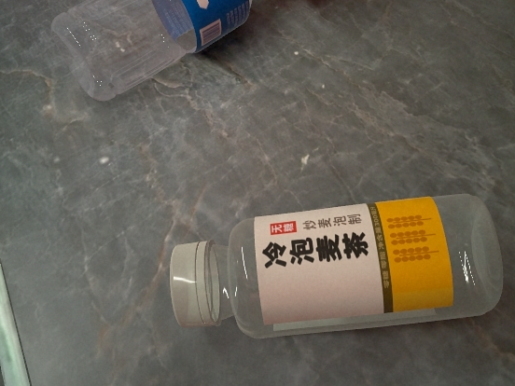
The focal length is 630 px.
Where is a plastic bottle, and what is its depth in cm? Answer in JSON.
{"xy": [391, 259], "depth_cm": 27.4}
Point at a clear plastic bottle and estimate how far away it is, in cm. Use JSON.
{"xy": [109, 50], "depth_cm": 38.4}
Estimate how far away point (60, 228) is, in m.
0.365
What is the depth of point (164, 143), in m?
0.399
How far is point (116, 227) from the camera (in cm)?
36.2
